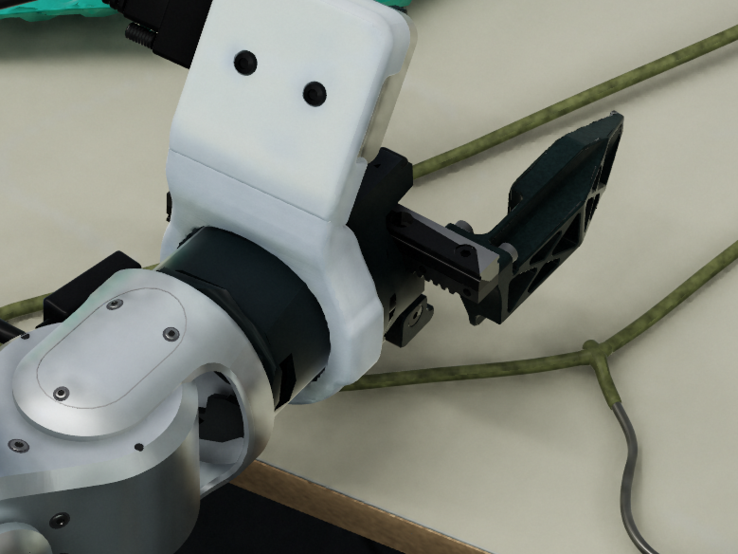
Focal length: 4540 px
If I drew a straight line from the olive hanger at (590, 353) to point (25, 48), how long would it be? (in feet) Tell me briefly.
Between the olive hanger at (590, 353) and point (25, 48), the distance is 0.7 ft.

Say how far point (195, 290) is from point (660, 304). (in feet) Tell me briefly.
Point (195, 290) and point (660, 304) sit about 0.5 ft from each other.

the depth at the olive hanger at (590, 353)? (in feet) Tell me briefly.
The distance between the lens and the olive hanger at (590, 353) is 4.0 ft.

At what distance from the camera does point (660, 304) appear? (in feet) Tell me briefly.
The depth of point (660, 304) is 4.1 ft.

